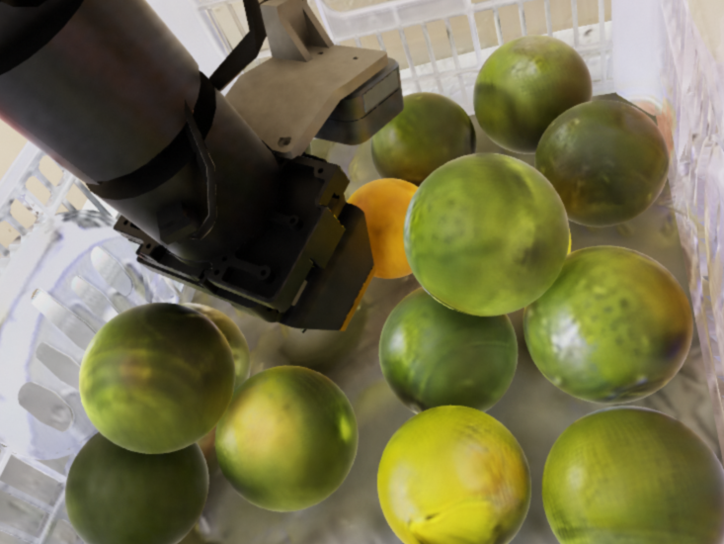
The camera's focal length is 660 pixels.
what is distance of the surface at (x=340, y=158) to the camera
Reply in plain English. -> In camera coordinates, the surface at (x=340, y=158) has a depth of 432 mm.
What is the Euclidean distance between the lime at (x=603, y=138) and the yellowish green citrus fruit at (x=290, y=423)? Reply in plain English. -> The distance of the lime at (x=603, y=138) from the yellowish green citrus fruit at (x=290, y=423) is about 179 mm.
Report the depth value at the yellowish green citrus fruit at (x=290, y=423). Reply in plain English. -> From the viewpoint of this photo, the yellowish green citrus fruit at (x=290, y=423) is 253 mm away.
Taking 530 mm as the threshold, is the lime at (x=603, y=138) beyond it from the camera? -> No.
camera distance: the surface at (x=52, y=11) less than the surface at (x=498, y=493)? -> Yes.
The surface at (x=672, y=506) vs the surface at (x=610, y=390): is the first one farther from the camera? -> No.
